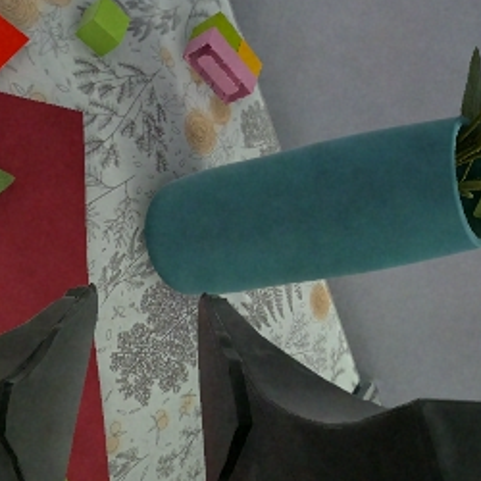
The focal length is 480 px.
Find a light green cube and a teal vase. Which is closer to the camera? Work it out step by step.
Light green cube: at (108, 29), depth ≈ 33.8 cm
Teal vase: at (260, 231), depth ≈ 29.8 cm
Comparison: 29.8 < 33.8
Answer: teal vase
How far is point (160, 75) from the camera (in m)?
0.404
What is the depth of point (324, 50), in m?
0.479
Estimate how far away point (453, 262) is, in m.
0.488
